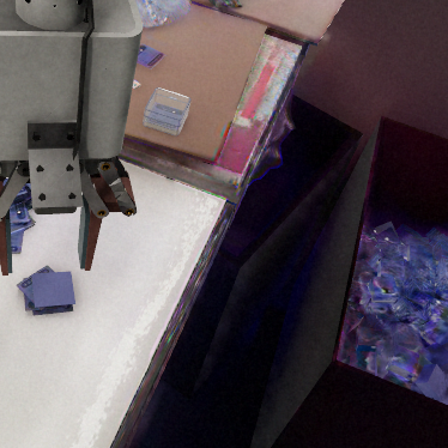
**Give your best guess for how wide the clear plastic box at (158, 107) is. I need it in meters.**
0.040 meters.

**The clear plastic box at (158, 107) is how far from the camera? I need it in meters.**
0.616 meters.

